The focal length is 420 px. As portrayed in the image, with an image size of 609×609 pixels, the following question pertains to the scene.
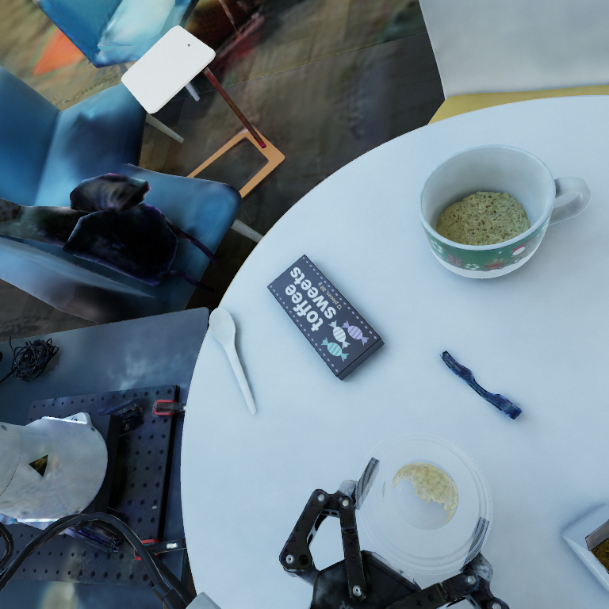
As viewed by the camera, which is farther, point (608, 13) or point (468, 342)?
point (608, 13)

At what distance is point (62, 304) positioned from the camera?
1193mm

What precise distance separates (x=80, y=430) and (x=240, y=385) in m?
0.355

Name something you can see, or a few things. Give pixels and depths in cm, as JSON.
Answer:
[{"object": "small clear cup", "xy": [386, 518], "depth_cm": 33.7}, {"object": "candy package", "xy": [303, 286], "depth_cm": 51.3}, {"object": "white spoon", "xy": [227, 329], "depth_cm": 55.1}]

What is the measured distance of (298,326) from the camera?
1.620 ft

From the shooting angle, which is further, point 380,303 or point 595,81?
point 595,81

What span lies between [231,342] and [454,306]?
272mm

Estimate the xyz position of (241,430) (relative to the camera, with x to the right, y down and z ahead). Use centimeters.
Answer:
(-7.4, 14.8, 49.1)

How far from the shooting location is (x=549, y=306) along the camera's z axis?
0.420m

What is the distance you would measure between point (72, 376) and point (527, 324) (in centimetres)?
83.9

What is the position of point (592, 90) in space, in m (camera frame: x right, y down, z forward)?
(0.577, -0.428, 0.838)

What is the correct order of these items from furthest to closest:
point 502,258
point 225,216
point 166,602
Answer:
point 225,216, point 502,258, point 166,602

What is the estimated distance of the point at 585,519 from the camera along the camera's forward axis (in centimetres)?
32.8

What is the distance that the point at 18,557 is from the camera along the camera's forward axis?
11.15 inches

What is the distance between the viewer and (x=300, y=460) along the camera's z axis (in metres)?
0.451

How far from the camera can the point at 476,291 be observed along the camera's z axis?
0.453m

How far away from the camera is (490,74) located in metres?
0.907

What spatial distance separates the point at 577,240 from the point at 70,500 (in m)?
0.763
